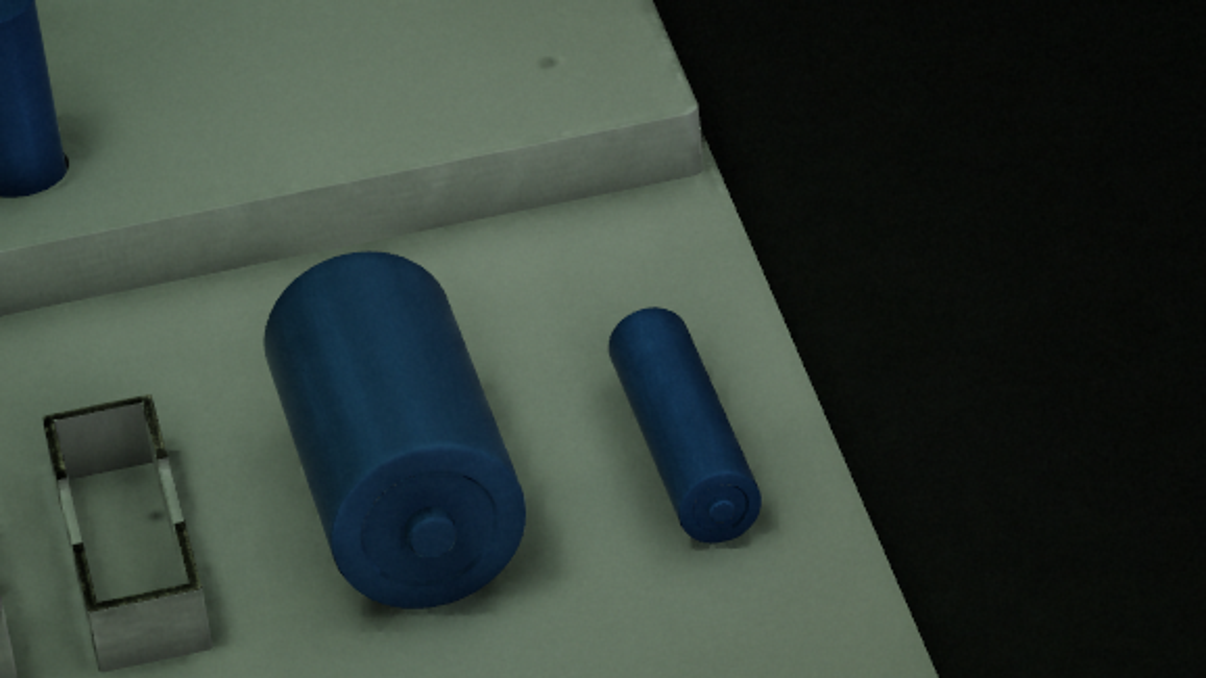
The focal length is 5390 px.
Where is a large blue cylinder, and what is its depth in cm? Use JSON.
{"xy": [405, 361], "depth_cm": 87.8}
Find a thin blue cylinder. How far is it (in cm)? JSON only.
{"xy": [664, 391], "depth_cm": 89.6}
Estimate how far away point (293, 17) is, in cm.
99.8
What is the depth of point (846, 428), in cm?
91.8
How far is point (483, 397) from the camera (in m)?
0.88
